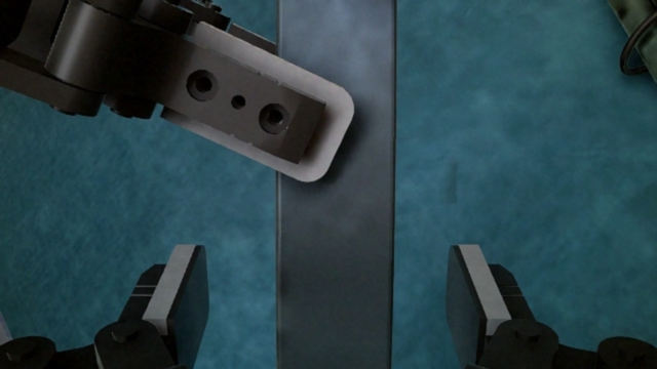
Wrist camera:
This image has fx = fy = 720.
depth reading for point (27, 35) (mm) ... 150
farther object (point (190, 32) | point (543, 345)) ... point (190, 32)
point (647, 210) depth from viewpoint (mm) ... 290
